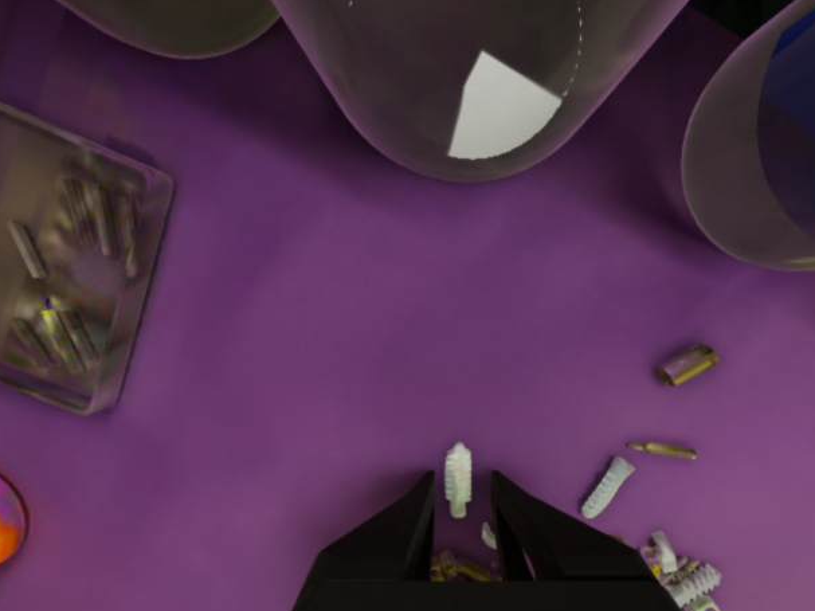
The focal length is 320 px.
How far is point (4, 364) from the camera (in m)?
0.14
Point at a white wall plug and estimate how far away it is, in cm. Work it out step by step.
Location: (457, 455)
Edge pixels: (457, 442), (457, 518)
Apparent size = 518 - 442 = 76 px
True size ~ 3.4 cm
Distance from the camera = focal length * true size / apparent size = 320 * 3.4 / 76 = 14.3 cm
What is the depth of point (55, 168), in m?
0.12
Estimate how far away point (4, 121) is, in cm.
12.2
